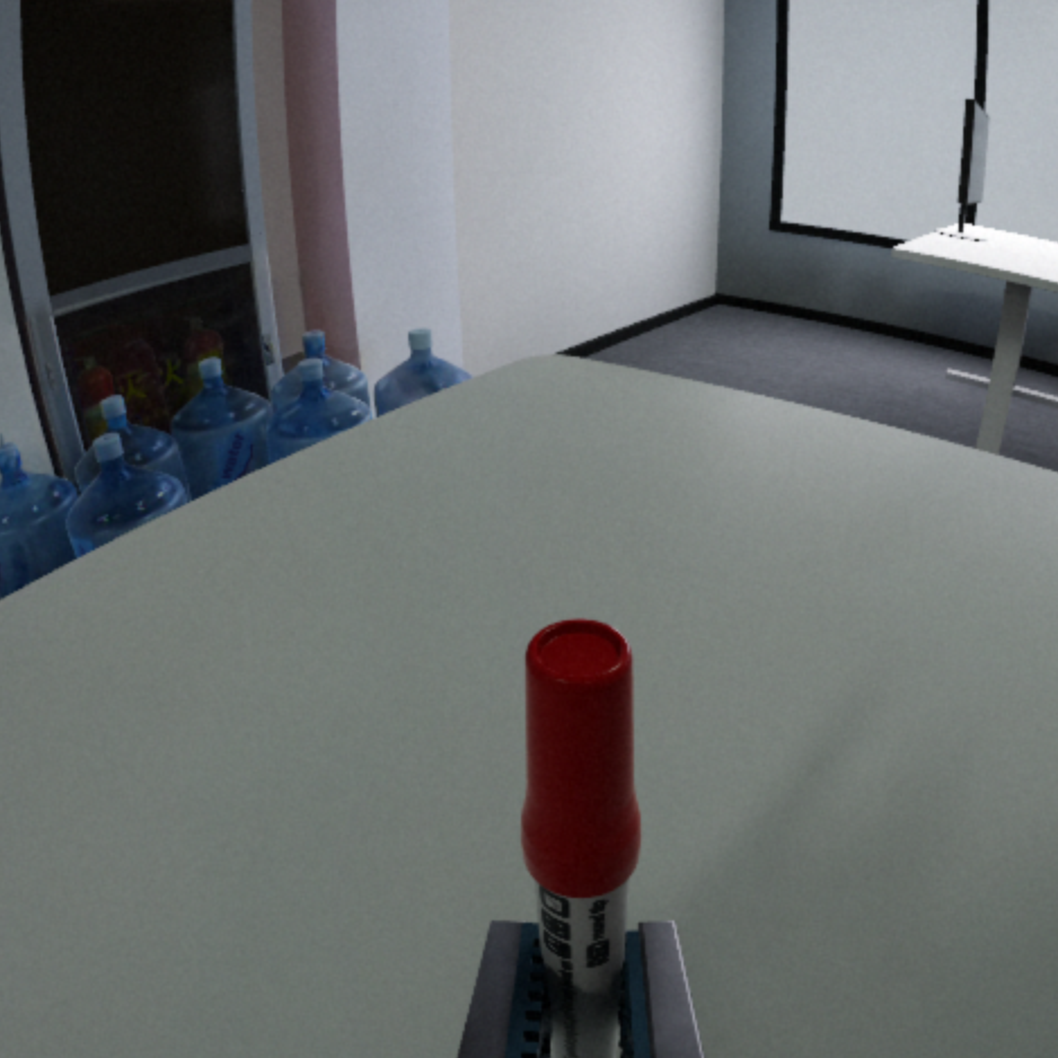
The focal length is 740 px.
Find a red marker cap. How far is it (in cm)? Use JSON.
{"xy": [571, 716], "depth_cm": 6.5}
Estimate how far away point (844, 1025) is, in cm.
15.9
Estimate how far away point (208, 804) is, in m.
0.22
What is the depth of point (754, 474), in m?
0.45
